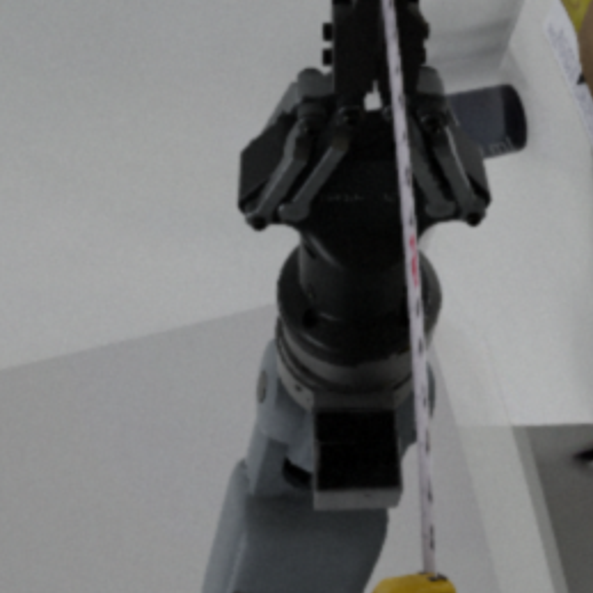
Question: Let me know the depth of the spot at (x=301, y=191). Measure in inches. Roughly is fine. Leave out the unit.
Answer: 10

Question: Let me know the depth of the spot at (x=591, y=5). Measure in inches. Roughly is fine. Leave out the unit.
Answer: 6

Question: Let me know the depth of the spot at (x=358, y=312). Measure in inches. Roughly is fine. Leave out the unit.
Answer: 12

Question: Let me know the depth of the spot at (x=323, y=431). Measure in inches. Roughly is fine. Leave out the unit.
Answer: 13

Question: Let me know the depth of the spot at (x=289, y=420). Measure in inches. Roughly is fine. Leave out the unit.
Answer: 16

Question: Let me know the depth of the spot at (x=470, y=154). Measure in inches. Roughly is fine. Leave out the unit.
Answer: 11

